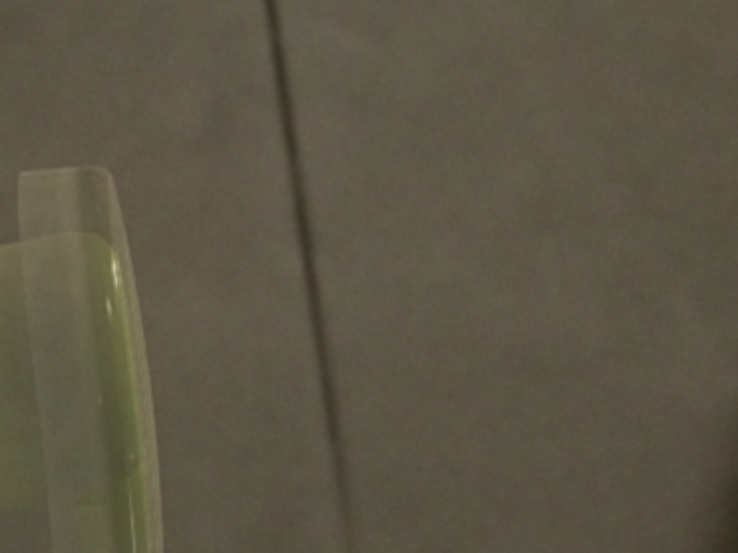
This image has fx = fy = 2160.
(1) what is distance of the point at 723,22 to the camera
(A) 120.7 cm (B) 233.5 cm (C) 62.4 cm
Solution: C
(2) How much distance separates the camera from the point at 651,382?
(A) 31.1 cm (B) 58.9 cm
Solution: B
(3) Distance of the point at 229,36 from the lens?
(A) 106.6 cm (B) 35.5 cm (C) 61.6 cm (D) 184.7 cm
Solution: C
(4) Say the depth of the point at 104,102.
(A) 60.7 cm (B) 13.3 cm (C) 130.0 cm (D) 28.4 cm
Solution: A
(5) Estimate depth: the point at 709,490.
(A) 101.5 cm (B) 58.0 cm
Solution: B
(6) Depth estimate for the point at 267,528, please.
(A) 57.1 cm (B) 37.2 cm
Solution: A
